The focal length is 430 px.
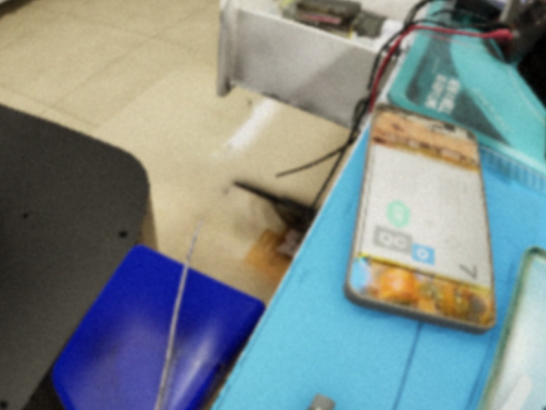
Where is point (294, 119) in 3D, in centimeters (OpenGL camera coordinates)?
(7.1, 28.9, -145.4)

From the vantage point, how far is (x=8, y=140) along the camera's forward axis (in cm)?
67.4

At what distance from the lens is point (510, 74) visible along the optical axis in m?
0.356

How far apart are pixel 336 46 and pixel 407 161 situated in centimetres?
37.8

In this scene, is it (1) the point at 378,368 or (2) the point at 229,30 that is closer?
(1) the point at 378,368

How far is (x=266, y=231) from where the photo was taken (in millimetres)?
1120

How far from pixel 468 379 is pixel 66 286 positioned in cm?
49.4

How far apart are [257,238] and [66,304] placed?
0.649 metres

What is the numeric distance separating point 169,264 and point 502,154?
0.367m

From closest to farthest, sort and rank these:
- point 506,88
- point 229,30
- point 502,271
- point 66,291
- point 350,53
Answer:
point 502,271 → point 506,88 → point 66,291 → point 350,53 → point 229,30

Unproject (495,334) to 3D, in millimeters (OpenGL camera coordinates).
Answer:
(101, -58, -173)

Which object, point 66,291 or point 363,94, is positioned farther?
point 363,94

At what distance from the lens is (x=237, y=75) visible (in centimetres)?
66.4

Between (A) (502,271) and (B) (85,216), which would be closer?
(A) (502,271)

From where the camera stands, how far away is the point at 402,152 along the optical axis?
0.234 metres

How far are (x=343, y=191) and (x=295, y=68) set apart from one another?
432 millimetres

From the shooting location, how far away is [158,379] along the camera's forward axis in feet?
1.294

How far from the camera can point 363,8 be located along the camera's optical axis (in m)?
0.783

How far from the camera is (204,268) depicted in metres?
1.024

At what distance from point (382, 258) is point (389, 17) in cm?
72.7

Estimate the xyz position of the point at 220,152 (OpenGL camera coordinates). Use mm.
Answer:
(-158, 158, -1300)

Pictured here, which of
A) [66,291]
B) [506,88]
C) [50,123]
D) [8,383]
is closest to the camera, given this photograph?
[506,88]

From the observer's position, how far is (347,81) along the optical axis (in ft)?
1.917
